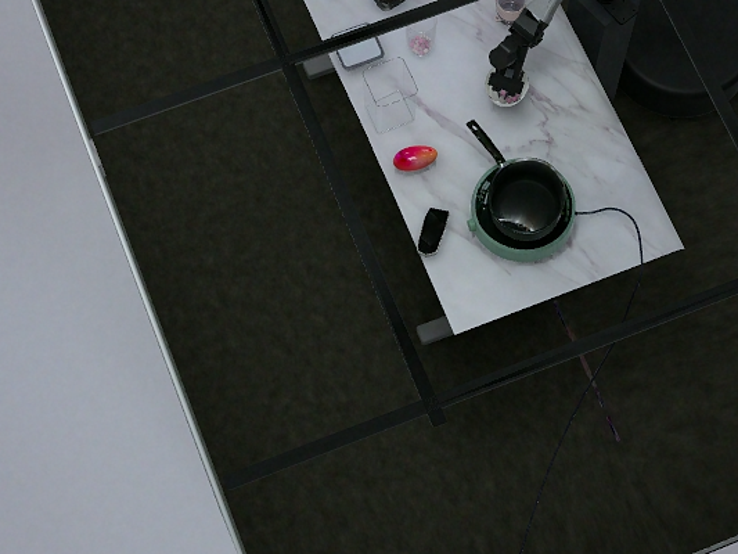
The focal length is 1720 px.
Between the clear holder at [388, 104] and the surface at [733, 261], the one that comes first in depth is the clear holder at [388, 104].
The black pot at [519, 186] is at a depth of 4.50m.
The depth at the surface at [396, 186] is 4.58m.
The z-distance from the camera to the surface at [144, 254] is 5.28m.
The surface at [597, 241] is at a depth of 4.52m.
The picture puts the surface at [526, 542] at a depth of 4.95m.
